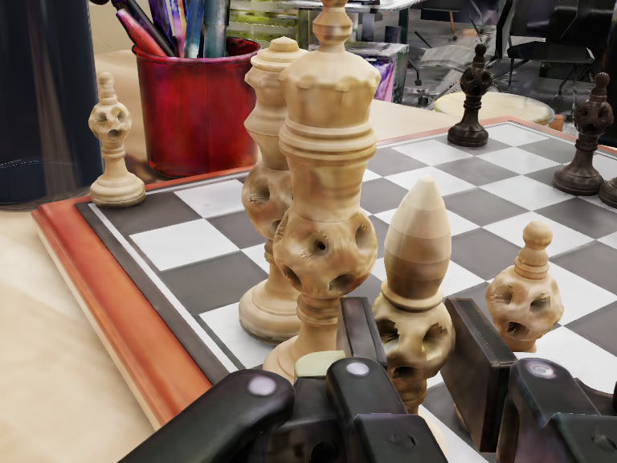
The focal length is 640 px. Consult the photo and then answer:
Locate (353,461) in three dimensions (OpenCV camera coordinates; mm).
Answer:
(7, 35, 98)

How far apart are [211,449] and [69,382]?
167mm

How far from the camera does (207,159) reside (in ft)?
1.366

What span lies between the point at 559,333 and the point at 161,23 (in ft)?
1.063

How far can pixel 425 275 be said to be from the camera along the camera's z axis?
5.66 inches

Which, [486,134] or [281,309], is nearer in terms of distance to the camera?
[281,309]

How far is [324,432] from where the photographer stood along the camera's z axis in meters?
0.115

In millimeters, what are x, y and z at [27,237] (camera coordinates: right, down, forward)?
(-152, 3, 347)

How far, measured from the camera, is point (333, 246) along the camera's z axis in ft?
0.580

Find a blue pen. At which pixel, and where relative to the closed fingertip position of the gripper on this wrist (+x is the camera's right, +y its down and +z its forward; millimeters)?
(194, 26), offset (-100, -161, 256)

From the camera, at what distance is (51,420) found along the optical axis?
0.735 feet

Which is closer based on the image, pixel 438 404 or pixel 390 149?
pixel 438 404

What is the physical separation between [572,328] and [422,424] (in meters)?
0.177

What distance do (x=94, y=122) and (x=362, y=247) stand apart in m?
0.190

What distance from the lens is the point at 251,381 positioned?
4.52 inches

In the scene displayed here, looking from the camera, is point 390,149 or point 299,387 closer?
point 299,387

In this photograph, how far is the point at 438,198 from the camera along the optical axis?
140mm

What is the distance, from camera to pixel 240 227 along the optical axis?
321 mm
